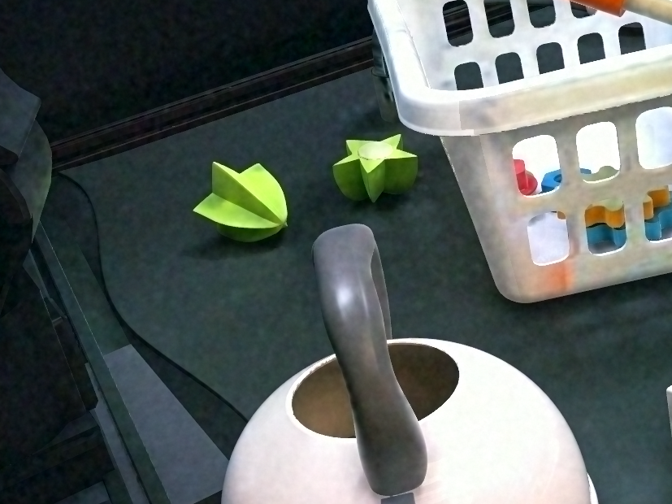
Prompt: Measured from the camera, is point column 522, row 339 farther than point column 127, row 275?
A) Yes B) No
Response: B)

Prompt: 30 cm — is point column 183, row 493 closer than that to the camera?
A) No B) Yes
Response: A)

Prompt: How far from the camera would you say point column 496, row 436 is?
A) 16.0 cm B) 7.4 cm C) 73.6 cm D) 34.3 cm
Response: D)

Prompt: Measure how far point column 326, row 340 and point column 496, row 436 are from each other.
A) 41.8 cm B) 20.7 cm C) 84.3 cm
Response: B)

